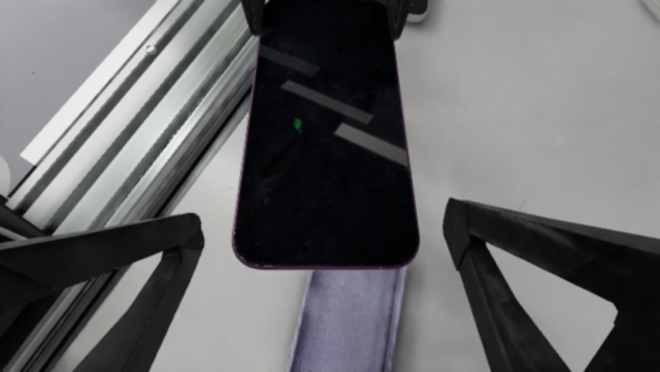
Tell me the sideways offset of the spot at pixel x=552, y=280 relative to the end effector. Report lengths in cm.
The side offset from the fingertips to the spot at pixel x=552, y=280 works out to 19.1 centimetres to the right.
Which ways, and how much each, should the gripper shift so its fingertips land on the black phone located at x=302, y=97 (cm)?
I can touch the black phone located at x=302, y=97 with my fingertips by moving 1.1 centimetres to the left, 4.8 centimetres up and 3.6 centimetres forward.
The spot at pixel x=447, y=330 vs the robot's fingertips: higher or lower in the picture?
In the picture, the spot at pixel x=447, y=330 appears lower than the robot's fingertips.
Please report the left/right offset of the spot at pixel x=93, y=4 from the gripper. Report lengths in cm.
The lateral move that lines the hand up with the spot at pixel x=93, y=4 is 22.1 centimetres to the left.
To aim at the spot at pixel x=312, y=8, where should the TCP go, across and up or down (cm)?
Depth aside, aligning with the spot at pixel x=312, y=8 needs a move of 0.8 centimetres to the left and 9.2 centimetres up.
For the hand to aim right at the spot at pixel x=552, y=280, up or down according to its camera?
From the wrist cam's viewpoint, getting the tool on the spot at pixel x=552, y=280 means going down.
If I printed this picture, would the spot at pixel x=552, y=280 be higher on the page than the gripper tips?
No.
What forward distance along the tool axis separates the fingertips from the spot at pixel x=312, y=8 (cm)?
The approach-axis offset between the TCP and the spot at pixel x=312, y=8 is 7.8 centimetres.
